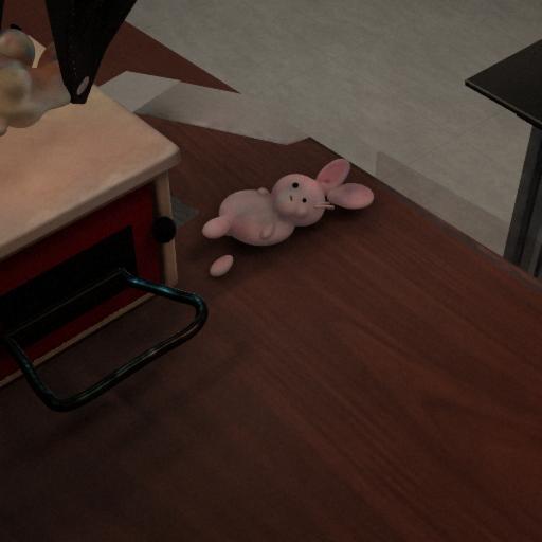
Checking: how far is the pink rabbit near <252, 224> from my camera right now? 62.0 cm
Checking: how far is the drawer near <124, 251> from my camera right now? 56.2 cm
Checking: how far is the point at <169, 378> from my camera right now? 56.2 cm
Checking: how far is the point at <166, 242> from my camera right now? 57.1 cm
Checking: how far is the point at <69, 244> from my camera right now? 53.1 cm
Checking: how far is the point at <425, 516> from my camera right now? 50.0 cm
